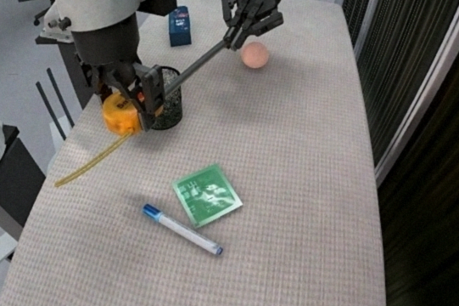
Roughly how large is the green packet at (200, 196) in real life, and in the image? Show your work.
Real size ≈ 8.5 cm
Edge pixels: (183, 206), (228, 182)
Size in the image = √((228 − 183)² + (206 − 182)²) = 51 px
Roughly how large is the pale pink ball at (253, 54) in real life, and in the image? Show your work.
Real size ≈ 6.2 cm
Edge pixels: (240, 54), (268, 54)
Size in the image = 268 − 240 = 28 px
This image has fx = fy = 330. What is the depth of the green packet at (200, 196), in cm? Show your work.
Depth = focal length × real size ÷ size in the image = 330 × 8.5 ÷ 51 = 55.0 cm
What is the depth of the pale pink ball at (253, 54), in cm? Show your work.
Depth = focal length × real size ÷ size in the image = 330 × 6.2 ÷ 28 = 73.1 cm
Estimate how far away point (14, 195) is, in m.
0.587
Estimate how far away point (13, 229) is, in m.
0.673
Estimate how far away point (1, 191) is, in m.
0.541
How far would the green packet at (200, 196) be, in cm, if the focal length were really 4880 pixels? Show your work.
Depth = focal length × real size ÷ size in the image = 4880 × 8.5 ÷ 51 = 813.3 cm
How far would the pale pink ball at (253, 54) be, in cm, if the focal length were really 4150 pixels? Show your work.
Depth = focal length × real size ÷ size in the image = 4150 × 6.2 ÷ 28 = 918.9 cm
